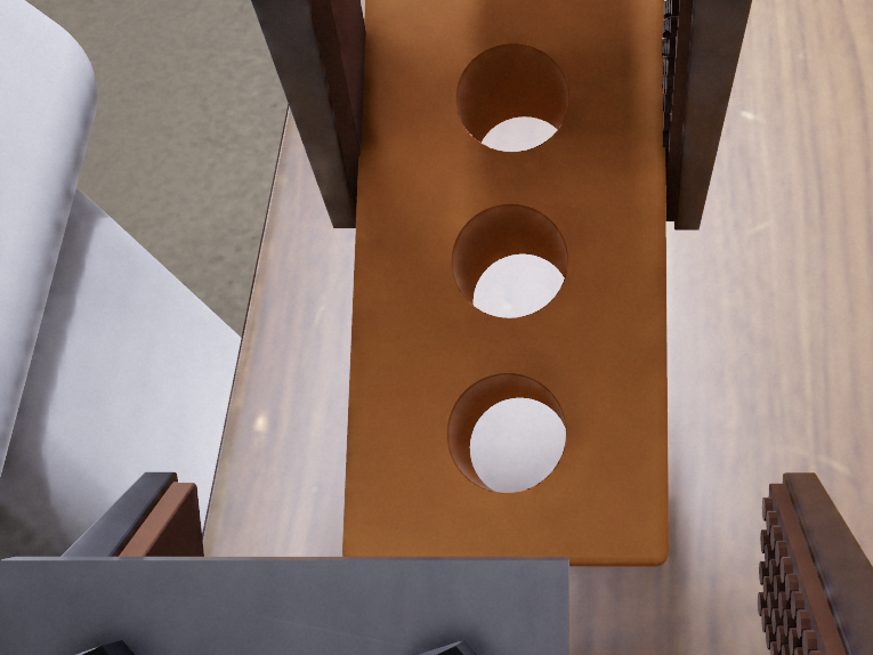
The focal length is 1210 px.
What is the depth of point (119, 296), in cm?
69.2
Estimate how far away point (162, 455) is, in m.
0.706
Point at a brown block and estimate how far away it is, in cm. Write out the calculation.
Pixel: (608, 360)
Edges: (354, 274), (666, 276)
Apparent size = sqrt((666 - 354)**2 + (276 - 274)**2) = 312 px
Real size ~ 5.2 cm
Depth = focal length * real size / apparent size = 1210 * 5.2 / 312 = 20.2 cm
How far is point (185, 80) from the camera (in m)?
1.528
